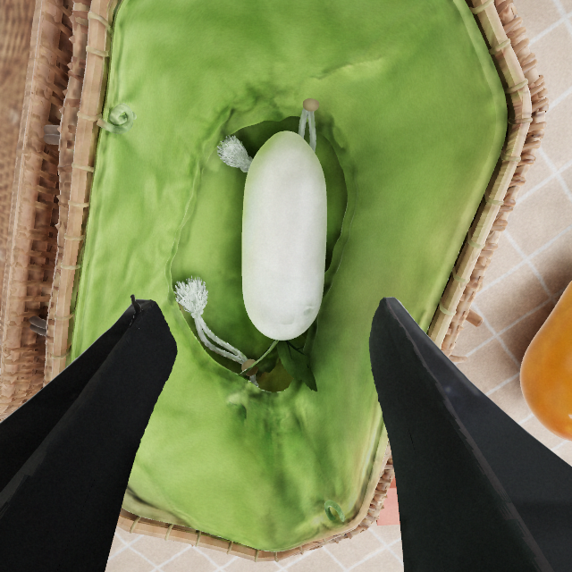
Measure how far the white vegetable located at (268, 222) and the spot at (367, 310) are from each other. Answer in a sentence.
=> The distance of the white vegetable located at (268, 222) from the spot at (367, 310) is about 0.072m.
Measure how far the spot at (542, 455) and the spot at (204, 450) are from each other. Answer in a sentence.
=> The distance of the spot at (542, 455) from the spot at (204, 450) is about 0.178m.
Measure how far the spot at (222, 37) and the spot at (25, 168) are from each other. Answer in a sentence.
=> The distance of the spot at (222, 37) from the spot at (25, 168) is about 0.103m.
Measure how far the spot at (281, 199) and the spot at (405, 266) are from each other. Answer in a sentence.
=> The distance of the spot at (281, 199) from the spot at (405, 266) is about 0.073m.
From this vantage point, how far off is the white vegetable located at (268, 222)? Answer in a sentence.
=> The white vegetable located at (268, 222) sits 0.181m from the camera.
